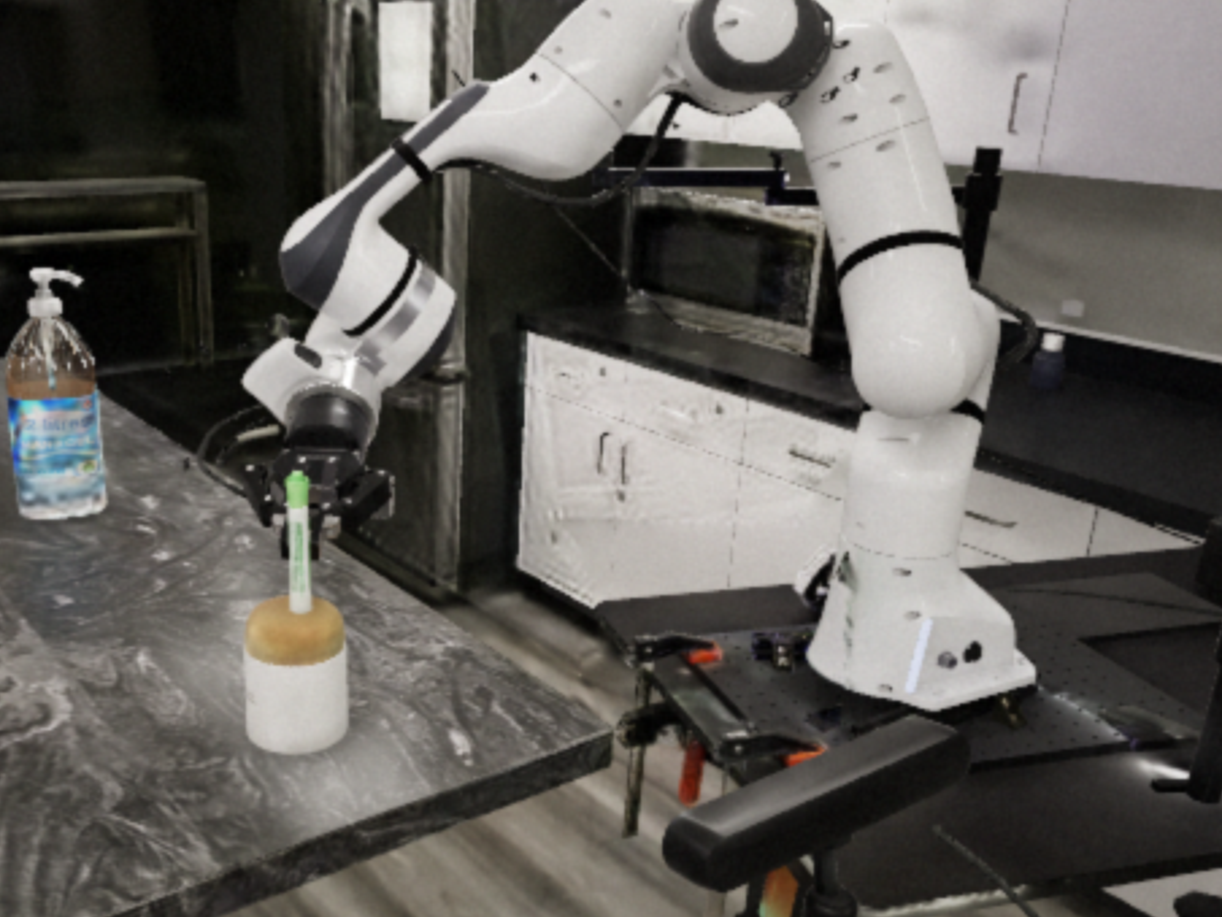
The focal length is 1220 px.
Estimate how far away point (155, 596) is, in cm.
132.0
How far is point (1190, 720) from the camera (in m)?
1.223
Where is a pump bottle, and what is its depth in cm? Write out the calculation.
Position in the image: (63, 472)
Opposite edges: (43, 316), (64, 516)
Apparent size = √((64 - 43)² + (516 - 316)²) = 201 px
Physical size ≈ 24.6 cm
Depth = focal length · physical size / apparent size = 1220 · 24.6 / 201 = 149.3 cm
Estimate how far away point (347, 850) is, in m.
0.946
